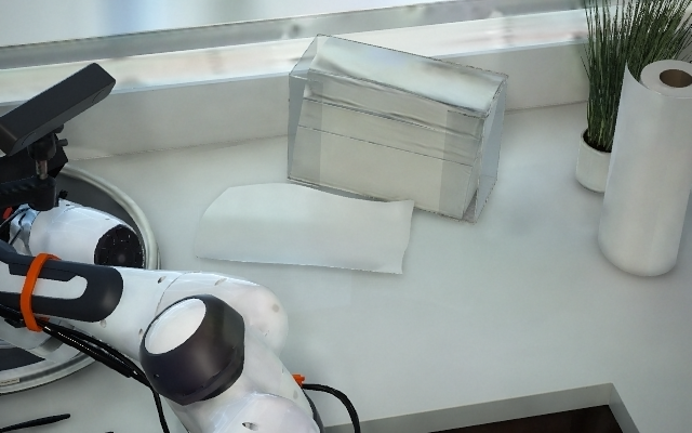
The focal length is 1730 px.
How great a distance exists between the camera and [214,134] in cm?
246.1

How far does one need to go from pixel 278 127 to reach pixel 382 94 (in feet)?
0.780

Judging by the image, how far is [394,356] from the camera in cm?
212.9

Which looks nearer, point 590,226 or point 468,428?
point 468,428

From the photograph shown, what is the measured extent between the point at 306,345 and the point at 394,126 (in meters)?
0.350

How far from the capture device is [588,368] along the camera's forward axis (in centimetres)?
212.5

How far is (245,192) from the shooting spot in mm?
2373

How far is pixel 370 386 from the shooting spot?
2.084 metres

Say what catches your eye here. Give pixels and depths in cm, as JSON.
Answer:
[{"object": "green plant", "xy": [614, 66], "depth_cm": 232.8}, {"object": "white paper towel roll", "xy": [641, 245], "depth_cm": 224.2}, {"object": "black plastic fork", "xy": [47, 421], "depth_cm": 200.8}, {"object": "white sheet", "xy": [279, 220], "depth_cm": 233.3}]

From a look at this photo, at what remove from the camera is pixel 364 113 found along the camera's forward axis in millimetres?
2321

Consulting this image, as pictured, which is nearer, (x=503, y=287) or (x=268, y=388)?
(x=268, y=388)

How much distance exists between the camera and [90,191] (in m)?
2.335

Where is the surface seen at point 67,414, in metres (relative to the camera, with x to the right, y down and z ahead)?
(-0.326, 0.231, 2.024)

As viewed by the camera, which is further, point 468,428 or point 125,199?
point 125,199

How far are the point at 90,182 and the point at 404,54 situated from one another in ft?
1.513

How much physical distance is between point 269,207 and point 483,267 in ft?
1.008

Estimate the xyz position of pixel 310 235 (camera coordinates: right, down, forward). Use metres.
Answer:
(-0.047, 0.025, 2.311)

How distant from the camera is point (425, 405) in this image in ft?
6.768
